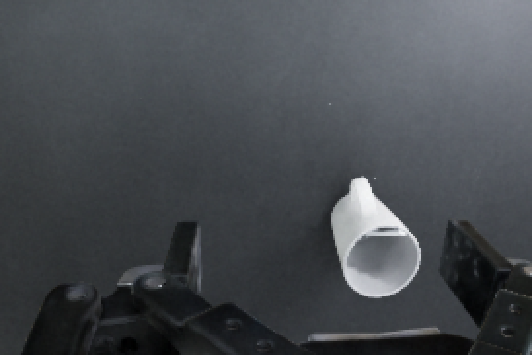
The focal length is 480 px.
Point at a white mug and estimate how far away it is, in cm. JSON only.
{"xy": [357, 252], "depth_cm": 57.9}
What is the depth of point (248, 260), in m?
0.622
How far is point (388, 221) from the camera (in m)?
0.478
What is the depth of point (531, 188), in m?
0.593
